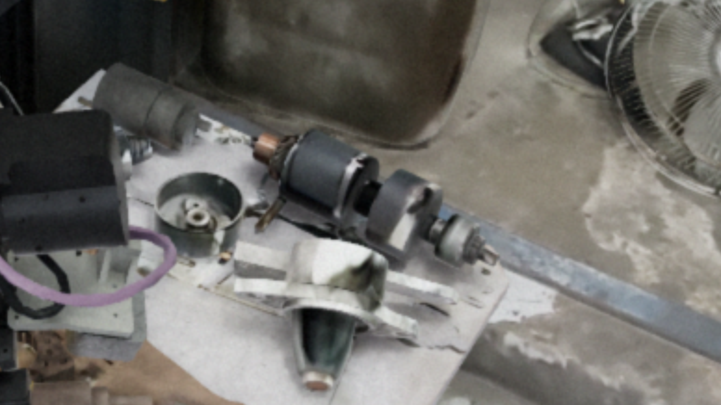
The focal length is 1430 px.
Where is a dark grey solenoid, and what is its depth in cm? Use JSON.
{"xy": [170, 125], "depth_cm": 115.0}
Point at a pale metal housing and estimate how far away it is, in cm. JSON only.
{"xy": [316, 279], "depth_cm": 100.2}
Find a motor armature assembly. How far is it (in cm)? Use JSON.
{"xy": [331, 182], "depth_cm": 110.1}
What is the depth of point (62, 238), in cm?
72.8
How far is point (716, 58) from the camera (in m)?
1.85
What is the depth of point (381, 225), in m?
1.09
